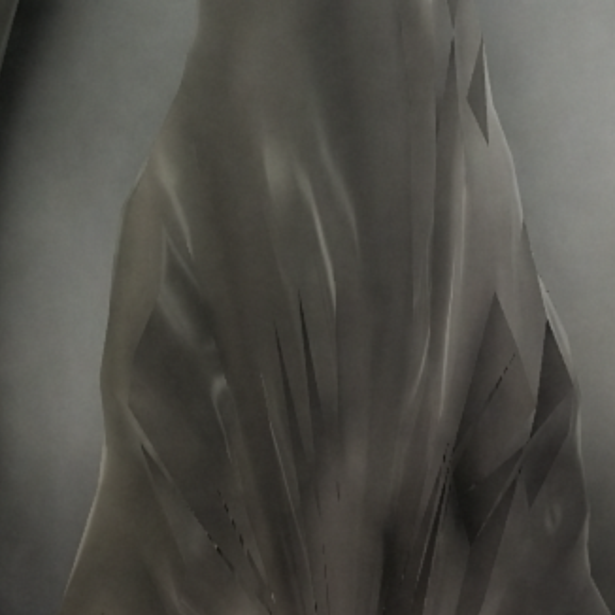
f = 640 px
Q1. So how far away from us is the spot at pixel column 157, row 404 in this picture?
A1. 68 millimetres.

Q2. how far between the spot at pixel column 306, row 117 and the spot at pixel column 157, row 404
A2. 33 millimetres.

Q3. Could you estimate how far the spot at pixel column 8, row 89 is from the camera?
A3. 114 millimetres.

